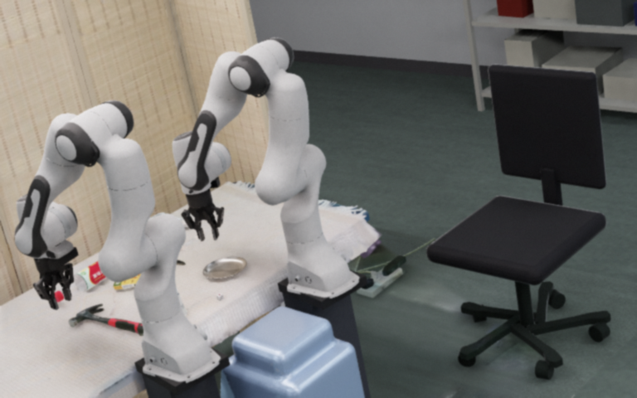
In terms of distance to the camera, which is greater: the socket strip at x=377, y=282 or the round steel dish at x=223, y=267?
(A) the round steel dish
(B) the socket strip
(B) the socket strip
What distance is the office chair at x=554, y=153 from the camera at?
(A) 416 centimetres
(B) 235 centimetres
(A) 416 centimetres
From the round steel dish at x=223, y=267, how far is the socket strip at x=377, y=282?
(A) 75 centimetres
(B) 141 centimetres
(B) 141 centimetres
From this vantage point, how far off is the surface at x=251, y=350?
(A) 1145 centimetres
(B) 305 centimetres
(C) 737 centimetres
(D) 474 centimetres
(B) 305 centimetres
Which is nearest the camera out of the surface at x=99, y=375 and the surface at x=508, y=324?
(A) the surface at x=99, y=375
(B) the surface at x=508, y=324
(A) the surface at x=99, y=375
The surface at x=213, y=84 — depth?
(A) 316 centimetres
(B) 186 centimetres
(A) 316 centimetres
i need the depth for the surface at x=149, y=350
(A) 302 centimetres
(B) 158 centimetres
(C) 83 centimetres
(A) 302 centimetres
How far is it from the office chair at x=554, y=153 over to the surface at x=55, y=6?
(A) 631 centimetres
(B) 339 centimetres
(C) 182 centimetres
(C) 182 centimetres
